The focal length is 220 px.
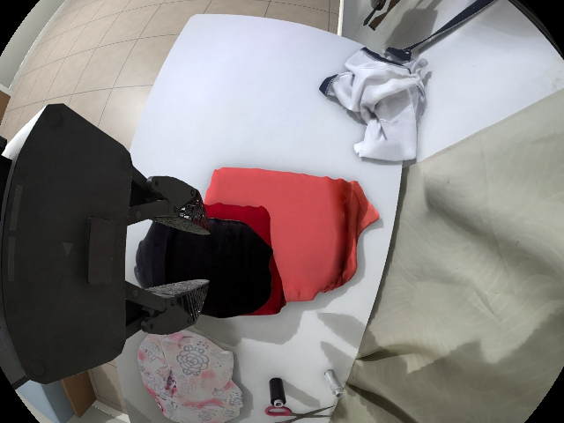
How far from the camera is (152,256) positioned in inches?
9.12

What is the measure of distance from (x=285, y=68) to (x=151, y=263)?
360 mm

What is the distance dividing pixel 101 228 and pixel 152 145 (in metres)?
0.30

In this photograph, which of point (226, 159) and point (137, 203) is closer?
point (137, 203)

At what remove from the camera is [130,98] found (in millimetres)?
998

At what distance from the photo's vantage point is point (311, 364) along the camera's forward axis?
0.30 metres

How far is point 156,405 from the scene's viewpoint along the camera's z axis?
26.9 centimetres

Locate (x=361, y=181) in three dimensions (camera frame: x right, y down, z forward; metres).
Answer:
(0.123, -0.047, 0.326)

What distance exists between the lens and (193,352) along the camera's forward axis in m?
0.28

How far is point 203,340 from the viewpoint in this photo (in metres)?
0.28

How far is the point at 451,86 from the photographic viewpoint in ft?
0.80

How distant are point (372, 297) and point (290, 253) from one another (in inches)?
6.51

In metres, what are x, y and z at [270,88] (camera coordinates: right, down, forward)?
(-0.019, -0.198, 0.319)

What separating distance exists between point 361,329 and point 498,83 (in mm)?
419

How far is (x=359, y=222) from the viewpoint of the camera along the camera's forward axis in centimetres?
31.4

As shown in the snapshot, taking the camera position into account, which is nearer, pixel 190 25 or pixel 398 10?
pixel 190 25

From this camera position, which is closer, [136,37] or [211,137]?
[211,137]
